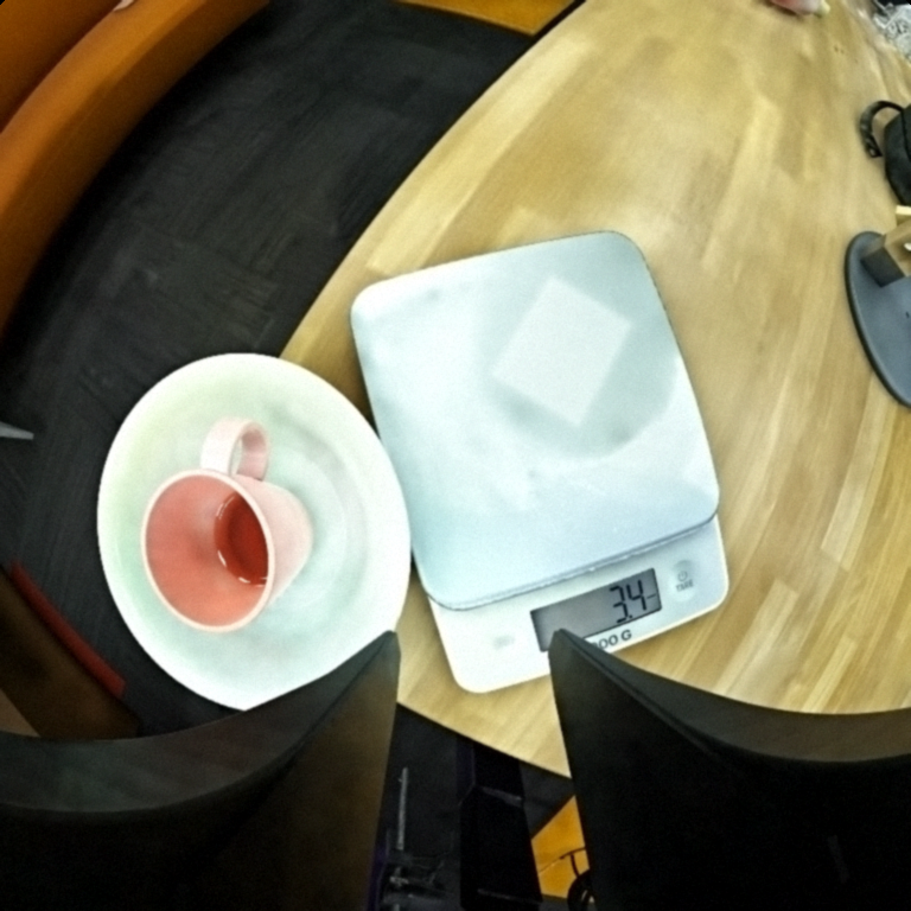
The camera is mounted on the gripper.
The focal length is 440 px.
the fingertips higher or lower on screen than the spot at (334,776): higher
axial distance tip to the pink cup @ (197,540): 6.6 cm
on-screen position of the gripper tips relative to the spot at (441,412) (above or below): below
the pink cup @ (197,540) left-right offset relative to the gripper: left 12.4 cm
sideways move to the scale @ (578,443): right 4.8 cm
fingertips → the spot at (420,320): 13.8 cm
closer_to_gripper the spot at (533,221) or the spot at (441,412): the spot at (441,412)
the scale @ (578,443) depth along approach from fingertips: 9.8 cm
